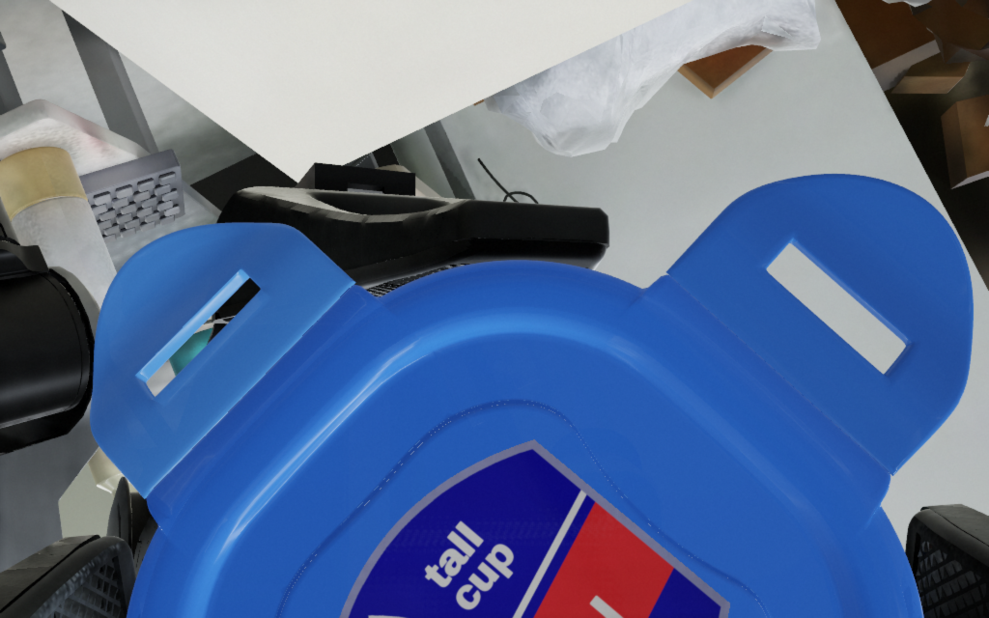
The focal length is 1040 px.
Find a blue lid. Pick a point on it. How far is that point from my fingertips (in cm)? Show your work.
Where the fingertips would meet: pixel (518, 600), depth ≈ 11.8 cm
Blue lid: pixel (680, 387), depth ≈ 11.4 cm
Ahead = object depth - fingertip depth = 11.4 - 11.8 = -0.4 cm
Right of the fingertips ≈ 1.8 cm
Down from the fingertips ≈ -2.5 cm
Total distance = √(ahead² + right² + down²) = √((-0.4)² + 1.8² + (-2.5)²) = 3.1 cm
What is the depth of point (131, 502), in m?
0.31
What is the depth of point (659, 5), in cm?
87.4
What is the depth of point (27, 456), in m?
0.41
